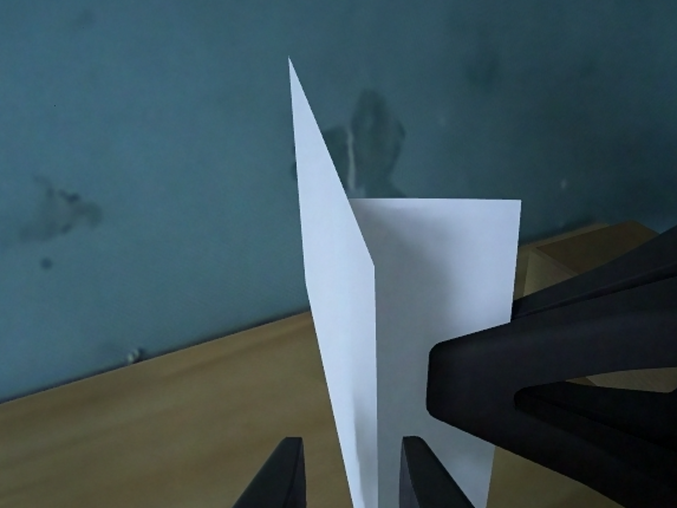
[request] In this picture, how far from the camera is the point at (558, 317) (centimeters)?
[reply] 10.8 cm.
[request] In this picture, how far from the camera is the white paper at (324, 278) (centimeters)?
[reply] 15.8 cm.
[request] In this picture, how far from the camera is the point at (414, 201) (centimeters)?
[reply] 10.4 cm.
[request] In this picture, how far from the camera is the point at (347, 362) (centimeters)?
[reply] 12.6 cm.
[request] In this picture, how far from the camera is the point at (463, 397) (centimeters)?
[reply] 11.5 cm.
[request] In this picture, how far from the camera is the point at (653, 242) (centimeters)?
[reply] 11.4 cm.
